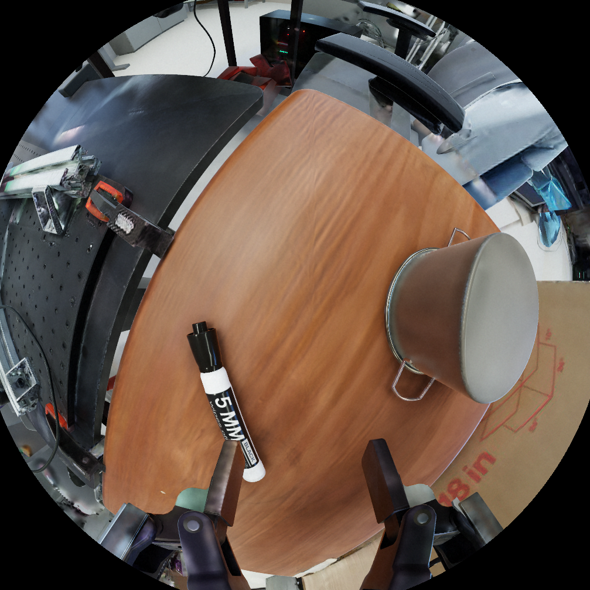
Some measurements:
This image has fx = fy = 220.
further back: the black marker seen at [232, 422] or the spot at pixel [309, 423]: spot at pixel [309, 423]
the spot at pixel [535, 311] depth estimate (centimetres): 7.3
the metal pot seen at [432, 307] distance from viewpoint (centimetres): 9.0
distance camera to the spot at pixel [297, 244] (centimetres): 13.1
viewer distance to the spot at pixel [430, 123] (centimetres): 22.8
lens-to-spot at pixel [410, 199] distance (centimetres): 13.7
